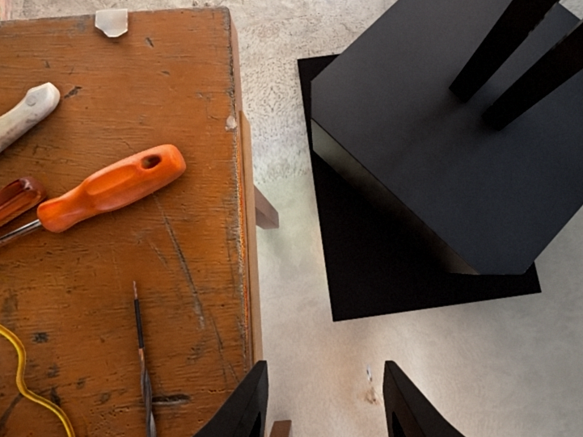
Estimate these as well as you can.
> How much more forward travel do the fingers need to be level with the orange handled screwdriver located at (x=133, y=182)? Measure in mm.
approximately 113 mm
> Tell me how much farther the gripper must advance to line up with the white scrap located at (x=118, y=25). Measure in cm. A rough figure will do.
approximately 19 cm
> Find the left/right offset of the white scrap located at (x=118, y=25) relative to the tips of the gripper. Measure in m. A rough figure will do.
0.15 m to the left
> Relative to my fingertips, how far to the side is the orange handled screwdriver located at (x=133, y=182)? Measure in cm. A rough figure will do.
12 cm to the left
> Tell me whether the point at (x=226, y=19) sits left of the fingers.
yes
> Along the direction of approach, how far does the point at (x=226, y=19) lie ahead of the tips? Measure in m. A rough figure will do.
approximately 0.20 m
